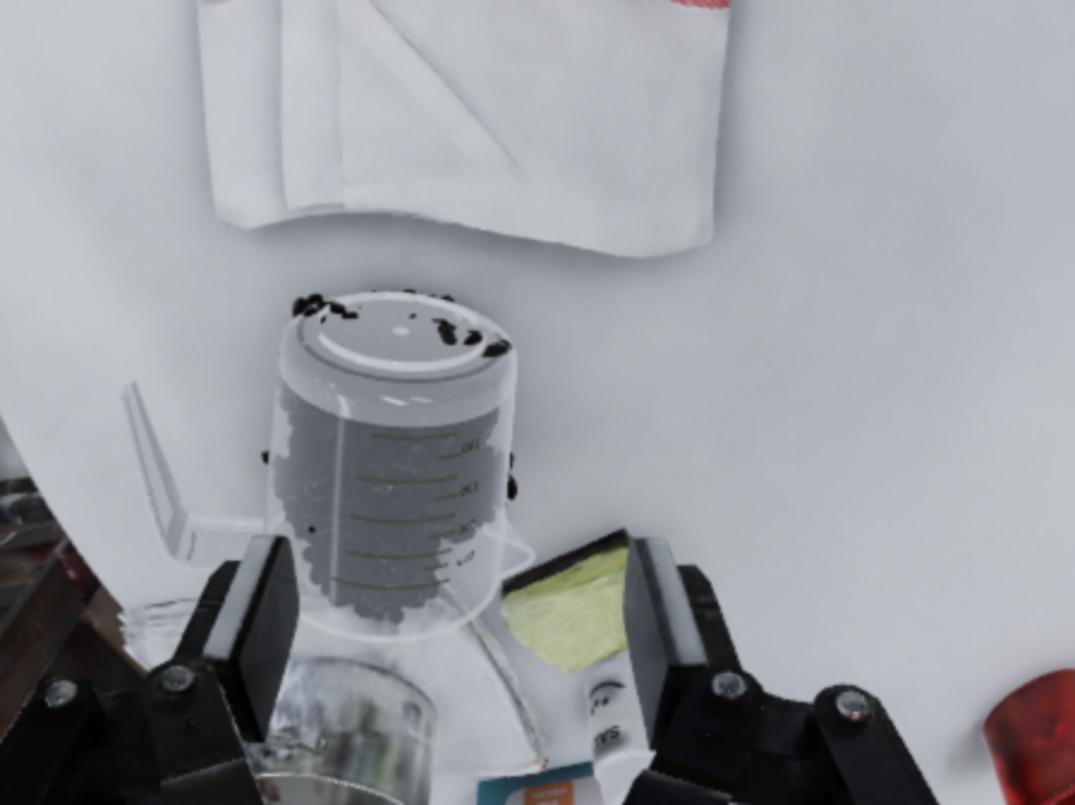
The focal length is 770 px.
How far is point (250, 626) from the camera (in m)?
0.118
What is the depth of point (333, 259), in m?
0.241
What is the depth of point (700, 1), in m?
0.179
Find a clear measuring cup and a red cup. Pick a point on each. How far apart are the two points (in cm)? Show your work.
Clear measuring cup: at (405, 468), depth ≈ 19.8 cm
Red cup: at (1040, 741), depth ≈ 32.5 cm
Offset in the image plane ≈ 37.5 cm
Depth offset = 32.5 - 19.8 = 12.7 cm
Distance = √(offset in the image plane² + depth offset²) = √(37.5² + 12.7²) = 39.6 cm
